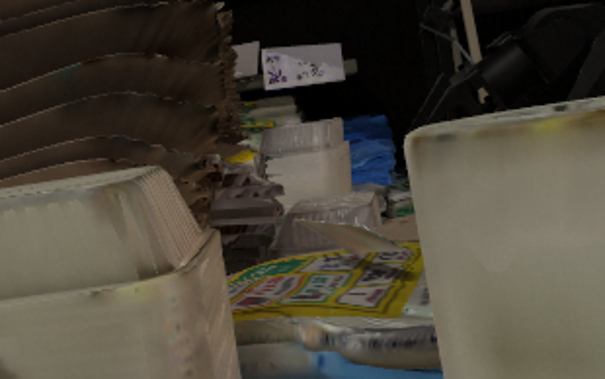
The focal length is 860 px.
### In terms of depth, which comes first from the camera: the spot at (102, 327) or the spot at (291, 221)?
spot at (102, 327)

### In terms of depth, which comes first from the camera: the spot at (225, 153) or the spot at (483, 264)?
spot at (483, 264)

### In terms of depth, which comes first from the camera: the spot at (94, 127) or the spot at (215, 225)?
spot at (94, 127)

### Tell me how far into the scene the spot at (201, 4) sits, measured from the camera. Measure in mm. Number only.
617

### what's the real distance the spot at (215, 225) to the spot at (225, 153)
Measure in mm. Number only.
225

